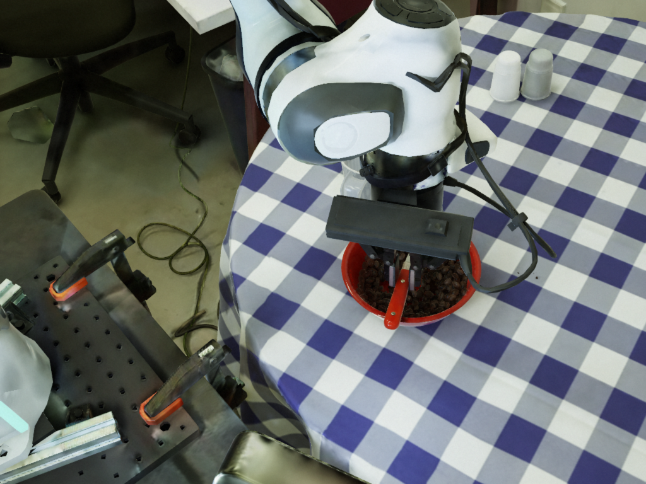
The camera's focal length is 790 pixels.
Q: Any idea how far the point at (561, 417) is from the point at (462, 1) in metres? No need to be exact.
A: 1.43 m
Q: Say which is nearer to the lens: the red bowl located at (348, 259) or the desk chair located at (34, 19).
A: the red bowl
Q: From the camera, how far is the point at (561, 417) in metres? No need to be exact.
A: 0.85 m
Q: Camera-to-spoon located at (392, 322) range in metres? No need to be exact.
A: 0.86 m
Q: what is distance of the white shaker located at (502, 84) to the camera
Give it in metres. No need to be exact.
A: 1.16 m
